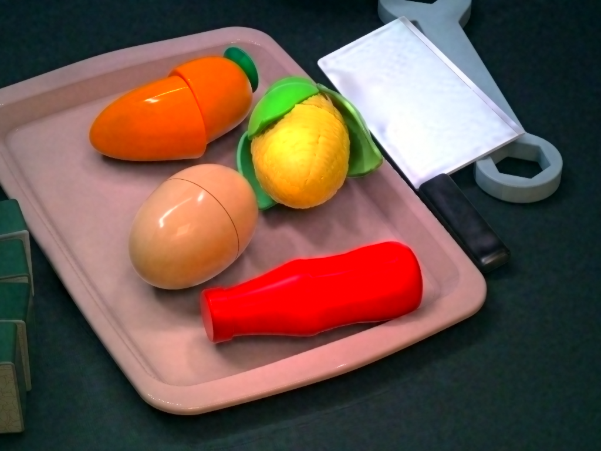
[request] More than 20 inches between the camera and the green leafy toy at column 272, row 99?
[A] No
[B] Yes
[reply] [B]
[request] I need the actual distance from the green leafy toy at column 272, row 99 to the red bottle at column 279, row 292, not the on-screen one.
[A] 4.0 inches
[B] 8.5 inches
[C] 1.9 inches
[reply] [A]
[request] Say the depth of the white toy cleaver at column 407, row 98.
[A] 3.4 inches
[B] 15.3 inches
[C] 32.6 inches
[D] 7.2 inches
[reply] [C]
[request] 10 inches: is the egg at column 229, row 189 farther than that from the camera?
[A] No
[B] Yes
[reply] [B]
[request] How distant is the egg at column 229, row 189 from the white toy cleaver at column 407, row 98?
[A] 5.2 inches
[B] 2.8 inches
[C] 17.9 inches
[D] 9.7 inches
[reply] [A]
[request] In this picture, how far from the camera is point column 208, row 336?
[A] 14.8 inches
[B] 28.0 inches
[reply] [B]
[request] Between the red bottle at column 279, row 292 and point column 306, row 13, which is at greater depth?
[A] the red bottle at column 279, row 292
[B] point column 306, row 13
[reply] [B]
